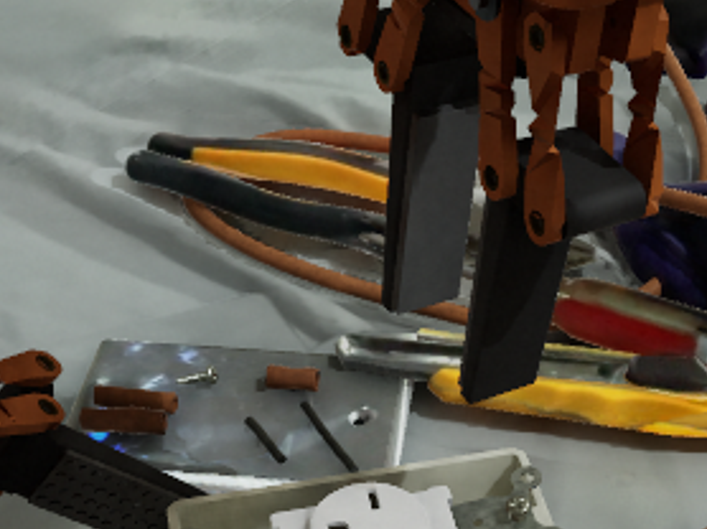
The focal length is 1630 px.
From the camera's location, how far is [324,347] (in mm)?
590

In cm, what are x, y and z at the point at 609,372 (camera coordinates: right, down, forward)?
(8.8, 3.7, 55.6)

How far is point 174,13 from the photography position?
2.613 ft

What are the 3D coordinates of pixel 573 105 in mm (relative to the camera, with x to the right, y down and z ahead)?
(97, -70, 722)

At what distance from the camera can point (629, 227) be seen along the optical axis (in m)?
0.628

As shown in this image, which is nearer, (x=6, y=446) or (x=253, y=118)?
(x=6, y=446)

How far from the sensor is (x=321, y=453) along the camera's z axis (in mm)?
536

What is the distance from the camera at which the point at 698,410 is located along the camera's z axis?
53.4cm

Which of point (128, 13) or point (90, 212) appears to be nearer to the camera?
point (90, 212)

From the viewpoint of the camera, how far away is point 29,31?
0.784m

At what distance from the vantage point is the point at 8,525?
523 millimetres

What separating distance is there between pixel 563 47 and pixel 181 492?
187 mm

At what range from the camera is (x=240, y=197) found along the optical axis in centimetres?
63.8

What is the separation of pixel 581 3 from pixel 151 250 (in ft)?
1.105

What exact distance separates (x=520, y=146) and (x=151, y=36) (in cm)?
43.1

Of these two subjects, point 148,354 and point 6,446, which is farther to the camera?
point 148,354

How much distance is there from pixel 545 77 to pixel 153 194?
0.349 metres

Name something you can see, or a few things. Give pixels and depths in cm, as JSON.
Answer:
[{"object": "yellow utility knife", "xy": [573, 382], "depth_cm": 54.7}, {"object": "reddish-brown offcut", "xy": [115, 418], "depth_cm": 54.3}]
